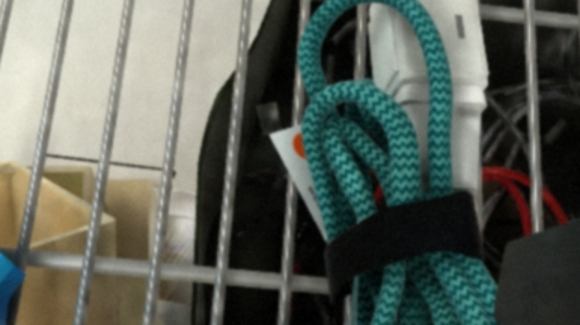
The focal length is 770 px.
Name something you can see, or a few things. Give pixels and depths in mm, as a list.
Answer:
- teal cable [407, 267]: 200 mm

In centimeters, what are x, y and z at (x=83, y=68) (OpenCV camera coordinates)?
(-27.1, -12.3, 100.3)

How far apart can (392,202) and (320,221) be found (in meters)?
0.030

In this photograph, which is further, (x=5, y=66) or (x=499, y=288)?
(x=5, y=66)

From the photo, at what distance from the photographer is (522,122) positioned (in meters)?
0.480

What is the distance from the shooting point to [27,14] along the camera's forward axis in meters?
1.020

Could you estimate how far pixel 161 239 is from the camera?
234mm

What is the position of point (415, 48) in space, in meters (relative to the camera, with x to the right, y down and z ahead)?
(0.034, -0.031, 0.210)

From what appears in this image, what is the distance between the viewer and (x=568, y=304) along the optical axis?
2.91 inches

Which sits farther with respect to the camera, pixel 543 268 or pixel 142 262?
pixel 142 262

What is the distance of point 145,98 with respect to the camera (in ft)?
3.278

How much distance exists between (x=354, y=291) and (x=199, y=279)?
2.22 inches

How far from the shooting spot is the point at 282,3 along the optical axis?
0.403 meters

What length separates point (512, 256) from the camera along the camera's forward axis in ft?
0.296

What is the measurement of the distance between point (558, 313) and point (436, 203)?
0.377 feet

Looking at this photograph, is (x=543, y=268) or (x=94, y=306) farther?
(x=94, y=306)

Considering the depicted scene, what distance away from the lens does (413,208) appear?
7.51 inches

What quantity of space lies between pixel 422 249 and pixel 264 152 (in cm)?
28.3
